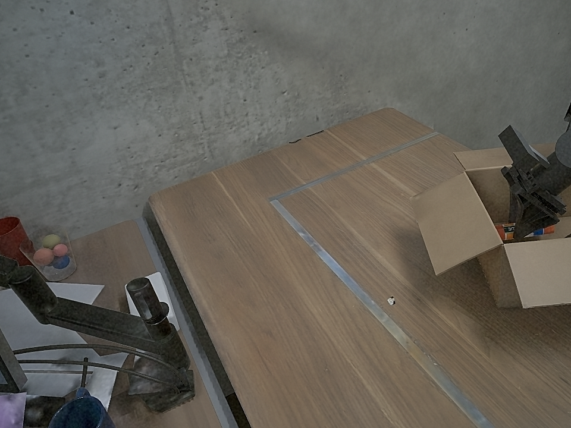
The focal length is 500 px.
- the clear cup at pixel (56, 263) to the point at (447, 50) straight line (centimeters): 120
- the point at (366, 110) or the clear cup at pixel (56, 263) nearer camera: clear cup at pixel (56, 263)
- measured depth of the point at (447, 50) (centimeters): 147
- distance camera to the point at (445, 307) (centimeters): 82
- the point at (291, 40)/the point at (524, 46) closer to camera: point at (291, 40)
